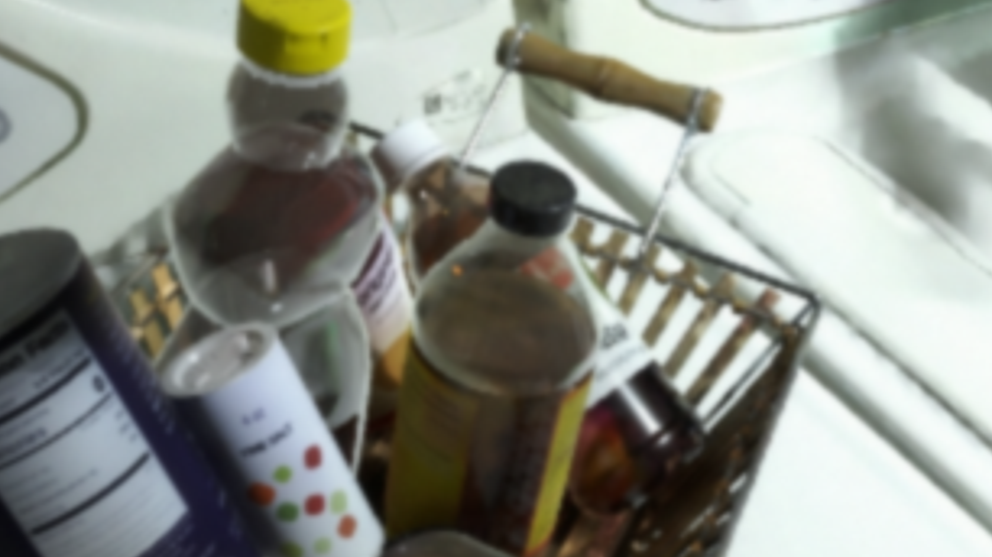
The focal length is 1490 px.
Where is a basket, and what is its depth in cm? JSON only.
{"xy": [578, 552], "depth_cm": 63.6}
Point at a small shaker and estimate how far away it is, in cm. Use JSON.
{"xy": [299, 471], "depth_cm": 49.1}
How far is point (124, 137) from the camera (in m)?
0.717
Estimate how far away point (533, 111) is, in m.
0.921
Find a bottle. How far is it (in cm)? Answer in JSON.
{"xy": [491, 331], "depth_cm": 51.3}
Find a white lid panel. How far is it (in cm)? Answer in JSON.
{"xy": [818, 234], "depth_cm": 84.1}
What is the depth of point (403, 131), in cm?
63.1
